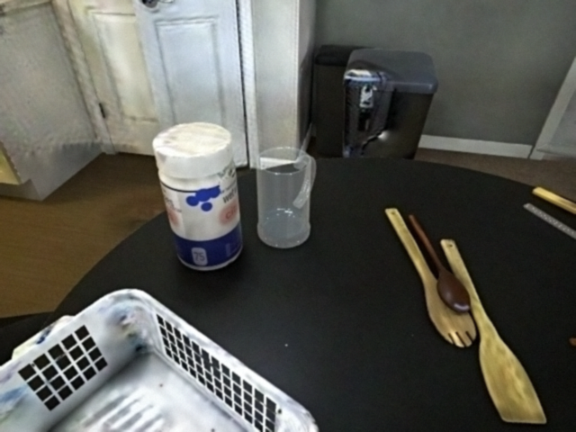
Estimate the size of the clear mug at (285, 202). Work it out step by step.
True span ≈ 17.1 cm
Opposite edges: (285, 146), (285, 248)
Apparent span = 248 − 146 = 102 px
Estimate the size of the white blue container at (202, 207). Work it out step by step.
True span ≈ 22.7 cm
Opposite edges: (188, 123), (217, 268)
Apparent span = √((217 − 188)² + (268 − 123)²) = 148 px
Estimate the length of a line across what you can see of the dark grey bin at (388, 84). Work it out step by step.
True span ≈ 37.0 cm
Opposite edges: (343, 102), (430, 105)
Apparent span = √((430 − 343)² + (105 − 102)²) = 87 px
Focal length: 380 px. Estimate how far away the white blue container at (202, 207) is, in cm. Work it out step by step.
Depth = focal length × true span ÷ apparent span = 380 × 22.7 ÷ 148 = 58.3 cm
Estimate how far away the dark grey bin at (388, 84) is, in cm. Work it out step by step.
Depth = focal length × true span ÷ apparent span = 380 × 37.0 ÷ 87 = 161.6 cm
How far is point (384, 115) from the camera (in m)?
1.698
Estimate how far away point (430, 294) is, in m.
0.561
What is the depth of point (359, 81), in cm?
161.7
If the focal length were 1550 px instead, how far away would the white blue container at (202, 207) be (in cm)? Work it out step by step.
Depth = focal length × true span ÷ apparent span = 1550 × 22.7 ÷ 148 = 237.7 cm
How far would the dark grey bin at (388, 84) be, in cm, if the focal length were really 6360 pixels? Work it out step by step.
Depth = focal length × true span ÷ apparent span = 6360 × 37.0 ÷ 87 = 2704.8 cm
